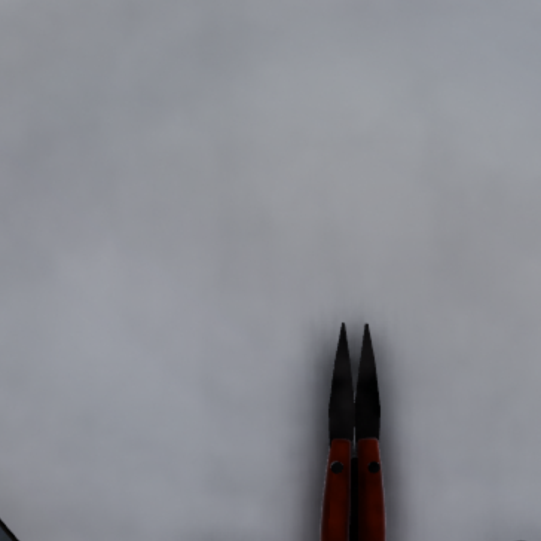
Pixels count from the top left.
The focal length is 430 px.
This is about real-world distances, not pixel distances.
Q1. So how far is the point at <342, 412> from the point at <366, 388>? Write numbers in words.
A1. nine millimetres

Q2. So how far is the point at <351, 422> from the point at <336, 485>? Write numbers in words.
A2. sixteen millimetres

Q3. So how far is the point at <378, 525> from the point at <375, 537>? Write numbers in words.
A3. three millimetres

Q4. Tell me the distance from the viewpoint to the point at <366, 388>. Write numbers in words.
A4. one hundred two millimetres

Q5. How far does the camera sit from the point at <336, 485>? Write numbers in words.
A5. ninety-two millimetres

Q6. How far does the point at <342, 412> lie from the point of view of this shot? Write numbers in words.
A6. one hundred millimetres

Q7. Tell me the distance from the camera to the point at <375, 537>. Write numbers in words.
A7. eighty-seven millimetres

